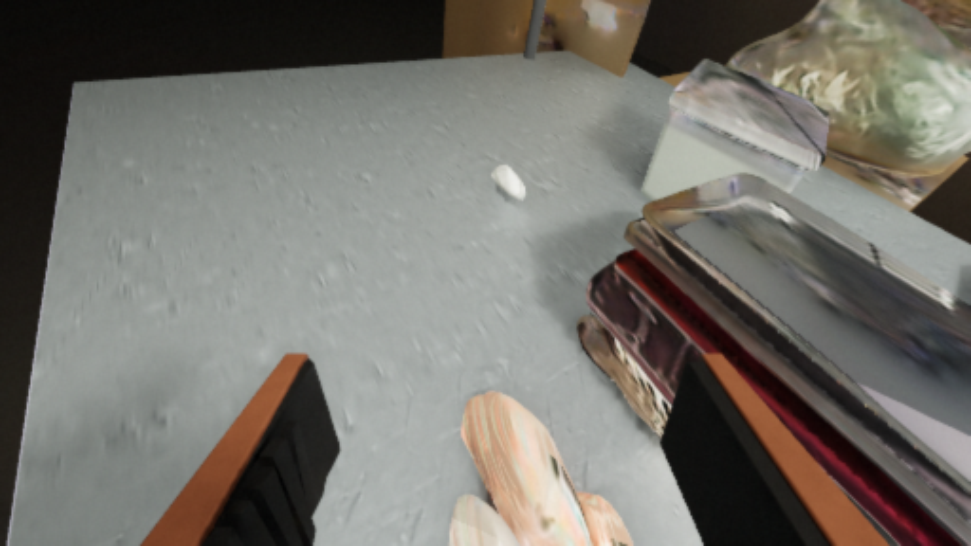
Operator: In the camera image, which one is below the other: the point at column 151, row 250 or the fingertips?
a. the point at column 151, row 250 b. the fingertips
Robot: b.
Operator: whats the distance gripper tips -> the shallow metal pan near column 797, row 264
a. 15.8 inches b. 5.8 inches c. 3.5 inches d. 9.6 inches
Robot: a.
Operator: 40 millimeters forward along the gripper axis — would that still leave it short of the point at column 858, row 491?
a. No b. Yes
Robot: b.
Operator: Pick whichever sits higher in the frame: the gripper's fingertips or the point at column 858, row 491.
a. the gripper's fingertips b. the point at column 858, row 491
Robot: a.
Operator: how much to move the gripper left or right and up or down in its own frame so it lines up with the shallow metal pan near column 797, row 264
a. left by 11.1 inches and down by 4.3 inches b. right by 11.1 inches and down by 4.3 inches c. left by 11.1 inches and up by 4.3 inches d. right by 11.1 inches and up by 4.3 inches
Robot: b.
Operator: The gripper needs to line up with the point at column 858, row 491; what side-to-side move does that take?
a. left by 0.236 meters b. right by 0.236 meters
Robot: b.
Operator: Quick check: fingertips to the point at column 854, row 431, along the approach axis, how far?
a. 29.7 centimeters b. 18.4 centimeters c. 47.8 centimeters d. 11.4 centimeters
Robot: d.
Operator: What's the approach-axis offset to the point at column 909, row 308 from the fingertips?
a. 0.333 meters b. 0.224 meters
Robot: b.
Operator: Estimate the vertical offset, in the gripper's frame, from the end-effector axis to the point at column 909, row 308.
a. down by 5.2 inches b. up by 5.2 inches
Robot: a.
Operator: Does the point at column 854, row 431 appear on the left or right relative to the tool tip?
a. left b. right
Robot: b.
